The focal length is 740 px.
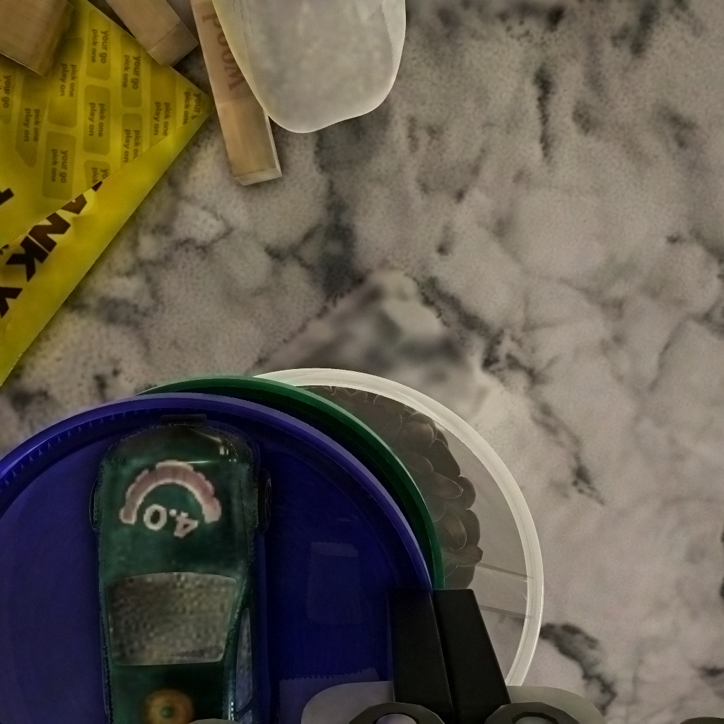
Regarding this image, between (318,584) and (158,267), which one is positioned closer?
(318,584)

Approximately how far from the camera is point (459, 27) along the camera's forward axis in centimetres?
25.7

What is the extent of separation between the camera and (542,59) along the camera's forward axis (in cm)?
25.8

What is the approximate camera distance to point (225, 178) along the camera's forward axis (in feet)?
0.865

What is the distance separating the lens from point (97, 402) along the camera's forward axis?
0.274 m

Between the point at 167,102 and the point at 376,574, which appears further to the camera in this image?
the point at 167,102

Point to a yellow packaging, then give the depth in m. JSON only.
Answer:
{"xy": [27, 273], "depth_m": 0.263}

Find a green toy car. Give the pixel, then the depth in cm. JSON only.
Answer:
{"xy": [178, 491], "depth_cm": 11.2}

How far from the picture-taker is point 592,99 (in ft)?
0.854

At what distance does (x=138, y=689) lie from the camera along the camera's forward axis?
0.108m

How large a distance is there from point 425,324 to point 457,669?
0.180 metres

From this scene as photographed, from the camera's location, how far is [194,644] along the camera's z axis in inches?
4.30

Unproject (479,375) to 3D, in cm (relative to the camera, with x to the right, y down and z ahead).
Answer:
(4.3, 0.5, 27.3)

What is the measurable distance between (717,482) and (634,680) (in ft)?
0.276

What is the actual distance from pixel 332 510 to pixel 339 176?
6.49 inches

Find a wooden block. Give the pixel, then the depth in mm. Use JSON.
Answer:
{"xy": [177, 39], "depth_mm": 241}

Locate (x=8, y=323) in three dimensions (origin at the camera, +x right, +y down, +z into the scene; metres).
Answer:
(-0.126, -0.014, 0.265)

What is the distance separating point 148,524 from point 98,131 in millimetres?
187

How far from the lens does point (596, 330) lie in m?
0.271
